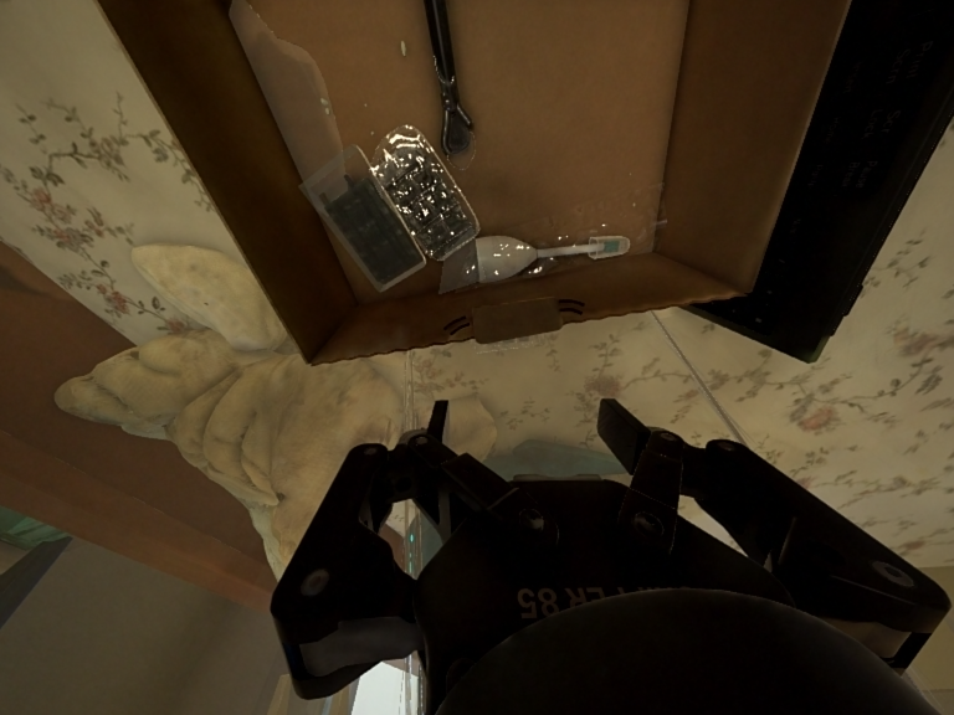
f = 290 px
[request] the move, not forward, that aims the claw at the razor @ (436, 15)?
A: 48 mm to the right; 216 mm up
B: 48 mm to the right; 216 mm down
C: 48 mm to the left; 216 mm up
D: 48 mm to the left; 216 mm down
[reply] C
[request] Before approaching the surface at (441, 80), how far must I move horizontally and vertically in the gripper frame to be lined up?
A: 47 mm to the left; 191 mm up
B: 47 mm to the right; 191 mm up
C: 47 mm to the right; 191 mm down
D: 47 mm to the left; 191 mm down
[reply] A
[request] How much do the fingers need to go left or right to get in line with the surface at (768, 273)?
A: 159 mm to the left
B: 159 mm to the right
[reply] B
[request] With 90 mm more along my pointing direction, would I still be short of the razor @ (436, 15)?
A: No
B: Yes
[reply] A
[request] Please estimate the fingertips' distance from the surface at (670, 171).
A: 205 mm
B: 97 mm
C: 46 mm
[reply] A
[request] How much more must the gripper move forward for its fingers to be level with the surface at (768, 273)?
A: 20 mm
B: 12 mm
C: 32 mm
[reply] C
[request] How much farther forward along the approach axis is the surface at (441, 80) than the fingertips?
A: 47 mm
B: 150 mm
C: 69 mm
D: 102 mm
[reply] C
